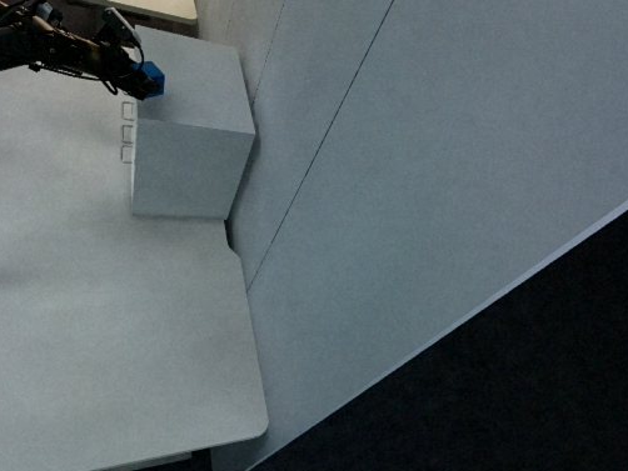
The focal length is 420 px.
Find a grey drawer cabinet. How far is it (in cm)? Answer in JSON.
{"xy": [193, 109], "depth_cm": 98.9}
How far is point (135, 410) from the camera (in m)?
0.905
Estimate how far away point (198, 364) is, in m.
1.010
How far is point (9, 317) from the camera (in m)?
0.909
